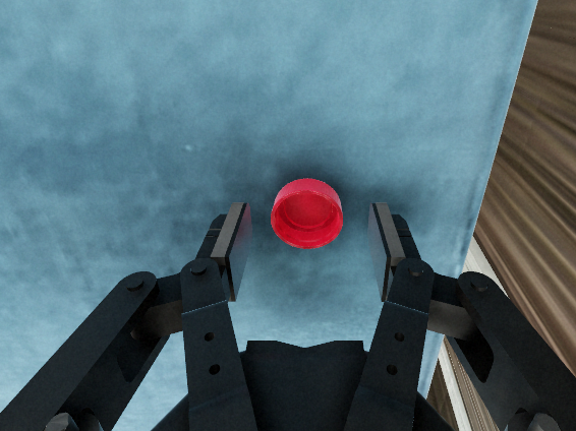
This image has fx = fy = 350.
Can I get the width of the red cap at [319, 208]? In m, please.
About 0.032 m.
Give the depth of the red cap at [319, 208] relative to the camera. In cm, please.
The red cap at [319, 208] sits about 16.6 cm away.
